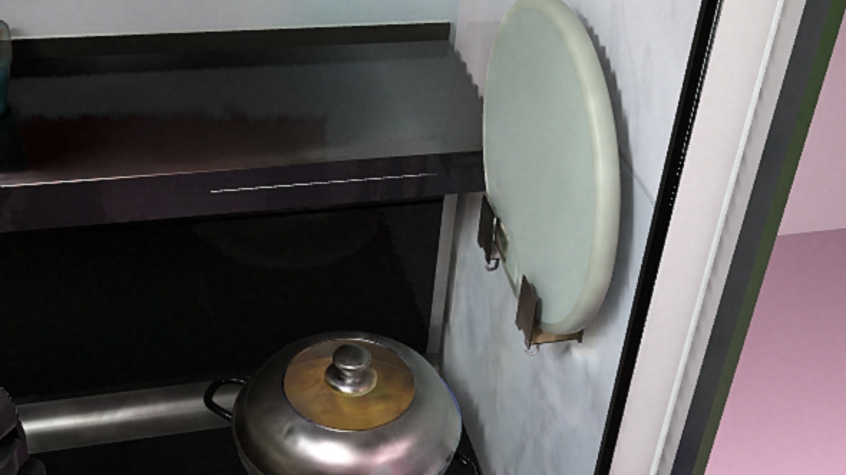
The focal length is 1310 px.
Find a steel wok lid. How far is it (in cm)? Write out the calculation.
Position in the image: (395, 434)
Opposite edges: (231, 418), (461, 418)
Span in the image = 461 - 231 = 230 px
True span ≈ 27.2 cm
Depth = focal length * true span / span in the image = 1310 * 27.2 / 230 = 154.9 cm
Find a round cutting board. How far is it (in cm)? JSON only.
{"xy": [541, 221], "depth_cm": 130.0}
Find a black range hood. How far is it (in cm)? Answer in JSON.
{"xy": [380, 112], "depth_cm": 150.1}
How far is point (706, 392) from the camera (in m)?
1.288
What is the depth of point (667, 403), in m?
1.313
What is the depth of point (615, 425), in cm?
130.2
